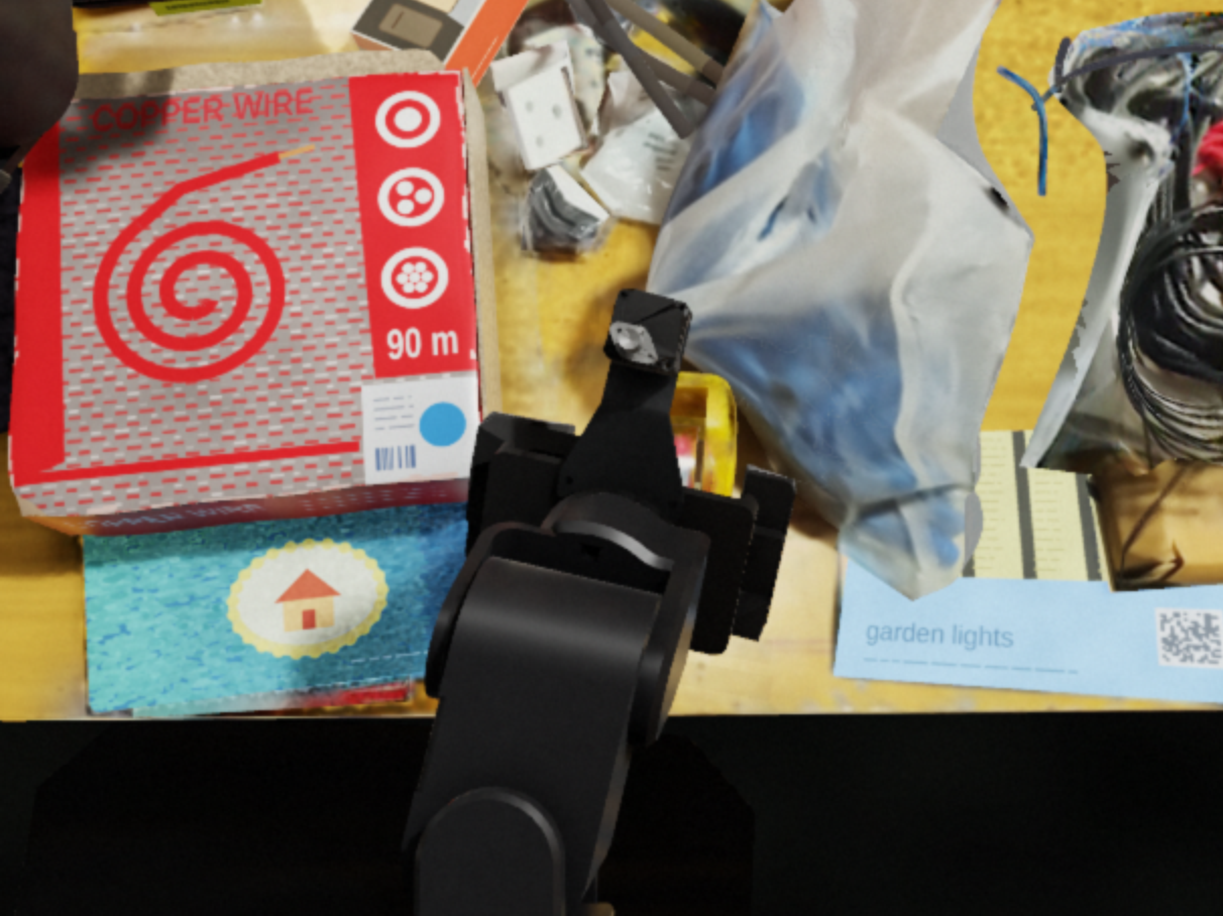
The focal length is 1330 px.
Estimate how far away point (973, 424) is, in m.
0.617
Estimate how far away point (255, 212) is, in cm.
66.9
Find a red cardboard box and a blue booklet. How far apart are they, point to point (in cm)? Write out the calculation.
Red cardboard box: at (235, 356), depth ≈ 64.8 cm
Blue booklet: at (194, 628), depth ≈ 66.6 cm
Offset across the image ≈ 13.8 cm
Depth offset = 66.6 - 64.8 = 1.8 cm
Total distance = √(offset across the image² + depth offset²) = √(13.8² + 1.8²) = 13.9 cm
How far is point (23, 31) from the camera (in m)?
0.460
